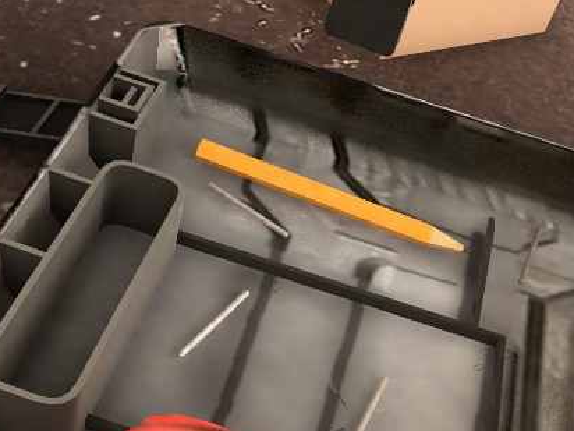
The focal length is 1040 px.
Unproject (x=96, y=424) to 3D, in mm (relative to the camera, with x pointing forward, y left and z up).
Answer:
(282, 52, -57)

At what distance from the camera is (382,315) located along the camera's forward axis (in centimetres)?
34.0

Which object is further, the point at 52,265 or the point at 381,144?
the point at 381,144

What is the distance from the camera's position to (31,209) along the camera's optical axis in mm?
312

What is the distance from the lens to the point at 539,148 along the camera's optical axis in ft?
1.262

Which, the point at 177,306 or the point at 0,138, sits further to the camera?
the point at 0,138

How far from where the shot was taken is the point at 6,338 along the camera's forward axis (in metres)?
0.275

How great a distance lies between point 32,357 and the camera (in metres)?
0.298

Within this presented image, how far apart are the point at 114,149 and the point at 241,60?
6.9 cm

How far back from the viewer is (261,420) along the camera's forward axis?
299 millimetres

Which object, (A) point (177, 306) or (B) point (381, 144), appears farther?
(B) point (381, 144)

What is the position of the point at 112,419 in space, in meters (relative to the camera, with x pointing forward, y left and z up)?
(0.289, 0.049, -0.057)

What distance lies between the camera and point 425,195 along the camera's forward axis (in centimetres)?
39.0

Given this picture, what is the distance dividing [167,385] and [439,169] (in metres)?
0.147

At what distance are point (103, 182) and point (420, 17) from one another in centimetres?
19.0

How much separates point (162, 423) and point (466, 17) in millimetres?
287

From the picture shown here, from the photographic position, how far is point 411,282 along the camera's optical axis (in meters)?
0.354
